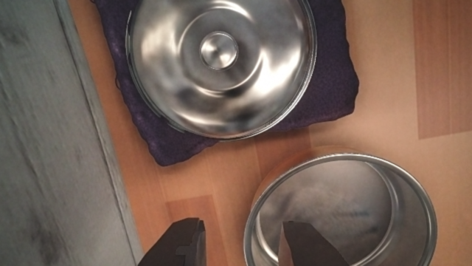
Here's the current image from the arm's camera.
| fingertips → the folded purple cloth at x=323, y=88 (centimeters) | 8.4 |
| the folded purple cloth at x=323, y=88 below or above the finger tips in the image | above |
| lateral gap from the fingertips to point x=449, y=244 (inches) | right: 5.0 |
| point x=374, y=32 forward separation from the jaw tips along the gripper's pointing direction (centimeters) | 5.5 |
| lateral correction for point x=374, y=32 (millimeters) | right: 67 |
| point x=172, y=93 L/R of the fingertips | left |
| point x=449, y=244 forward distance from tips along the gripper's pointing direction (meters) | 0.054 |
